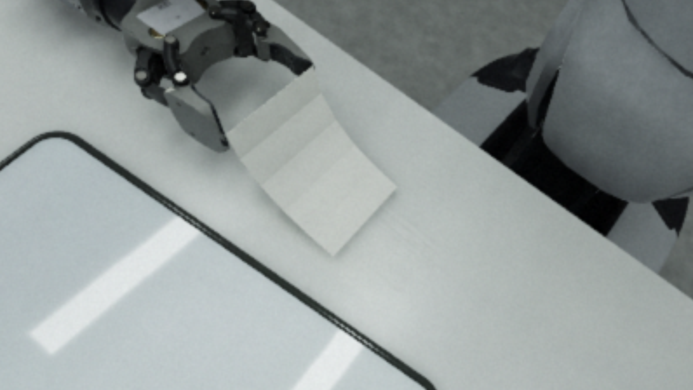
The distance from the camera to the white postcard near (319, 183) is 412 millimeters.
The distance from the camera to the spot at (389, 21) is 1549 millimeters.
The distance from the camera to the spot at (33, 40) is 497 millimeters.
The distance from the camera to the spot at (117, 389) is 351 millimeters.
